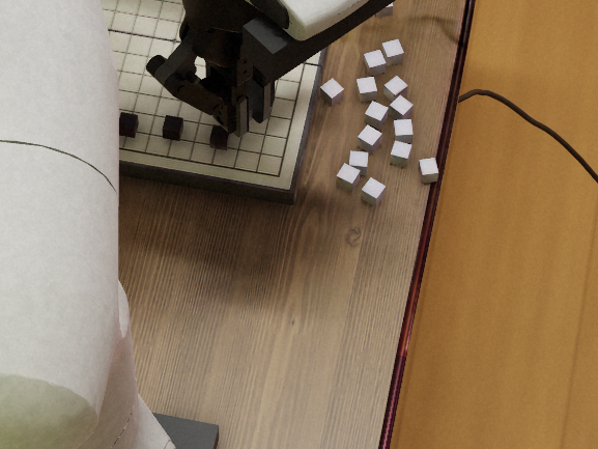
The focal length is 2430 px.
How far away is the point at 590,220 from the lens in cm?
236.4

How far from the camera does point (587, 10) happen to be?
2.485m

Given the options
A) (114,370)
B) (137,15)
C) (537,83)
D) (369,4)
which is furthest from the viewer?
(537,83)

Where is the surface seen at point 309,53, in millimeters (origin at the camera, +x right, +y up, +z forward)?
(6, 93, 1320)

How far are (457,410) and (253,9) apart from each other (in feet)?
3.214

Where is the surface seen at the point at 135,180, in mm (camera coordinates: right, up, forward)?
(-102, 27, 1508)

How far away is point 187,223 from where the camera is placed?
4.901 ft

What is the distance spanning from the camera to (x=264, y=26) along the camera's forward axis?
1303 mm

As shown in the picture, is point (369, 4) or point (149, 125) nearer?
point (369, 4)

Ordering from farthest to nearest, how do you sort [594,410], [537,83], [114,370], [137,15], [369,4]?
[537,83] → [594,410] → [137,15] → [369,4] → [114,370]

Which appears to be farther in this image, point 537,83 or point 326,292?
point 537,83

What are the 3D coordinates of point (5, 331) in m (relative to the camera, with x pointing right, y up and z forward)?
(-0.122, -0.045, 1.013)

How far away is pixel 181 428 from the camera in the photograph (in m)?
1.404

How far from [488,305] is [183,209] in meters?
0.860

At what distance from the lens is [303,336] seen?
1457mm

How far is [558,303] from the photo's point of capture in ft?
7.608

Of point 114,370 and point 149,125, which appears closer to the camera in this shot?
point 114,370

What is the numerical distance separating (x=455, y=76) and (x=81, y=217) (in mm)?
540

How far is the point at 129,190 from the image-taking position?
4.937ft

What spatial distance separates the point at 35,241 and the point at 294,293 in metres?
0.453

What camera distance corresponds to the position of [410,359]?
7.503 ft

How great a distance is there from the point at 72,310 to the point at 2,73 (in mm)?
114

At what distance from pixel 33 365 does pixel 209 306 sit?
1.499 feet
